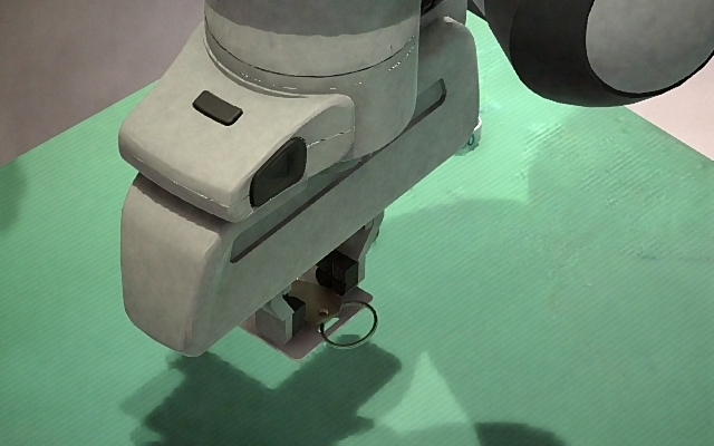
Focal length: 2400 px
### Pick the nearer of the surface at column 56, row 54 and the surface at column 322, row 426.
the surface at column 322, row 426

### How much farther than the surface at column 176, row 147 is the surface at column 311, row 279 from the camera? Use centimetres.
around 15.5 cm

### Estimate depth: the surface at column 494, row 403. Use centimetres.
around 113.4 cm

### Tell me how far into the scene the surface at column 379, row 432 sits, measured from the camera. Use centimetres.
around 111.9 cm

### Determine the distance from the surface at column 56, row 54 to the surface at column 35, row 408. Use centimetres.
around 67.2 cm

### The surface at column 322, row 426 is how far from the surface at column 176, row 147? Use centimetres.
around 22.0 cm

